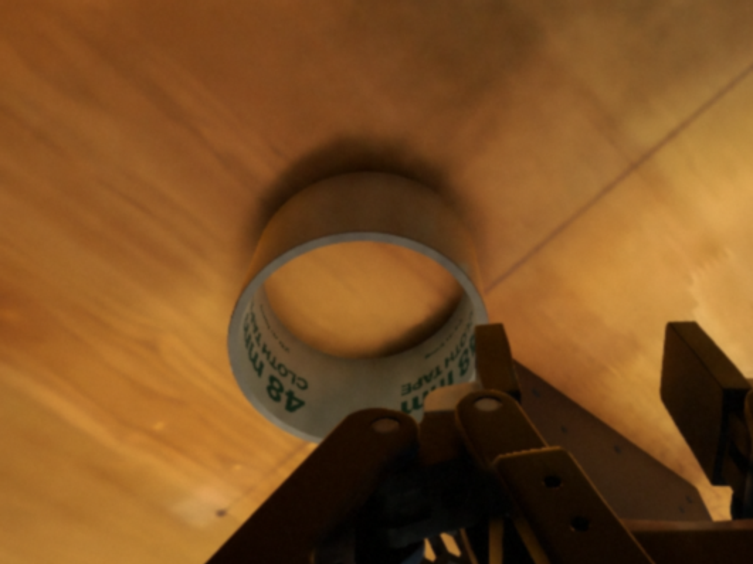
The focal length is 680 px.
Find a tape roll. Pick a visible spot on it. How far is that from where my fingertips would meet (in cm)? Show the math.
Where the fingertips would meet: pixel (583, 359), depth ≈ 17.0 cm
Tape roll: pixel (339, 206), depth ≈ 21.8 cm
Ahead = object depth - fingertip depth = 21.8 - 17.0 = 4.8 cm
Right of the fingertips ≈ -6.9 cm
Down from the fingertips ≈ -4.4 cm
Distance = √(ahead² + right² + down²) = √(4.8² + (-6.9)² + (-4.4)²) = 9.5 cm
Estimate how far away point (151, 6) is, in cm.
21.1
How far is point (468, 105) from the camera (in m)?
0.234
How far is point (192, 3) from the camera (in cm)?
21.1
